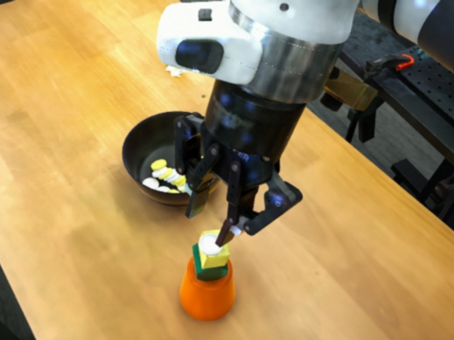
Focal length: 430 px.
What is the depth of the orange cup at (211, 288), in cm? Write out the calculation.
Actual size ≈ 7.1 cm
Opposite edges: (181, 286), (235, 291)
Size in the image = √((235 - 181)² + (291 - 286)²) = 54 px
Depth = focal length · actual size / size in the image = 430 · 7.1 / 54 = 56.5 cm
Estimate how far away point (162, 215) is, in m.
0.67
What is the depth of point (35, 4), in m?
1.00
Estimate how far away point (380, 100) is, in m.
0.83
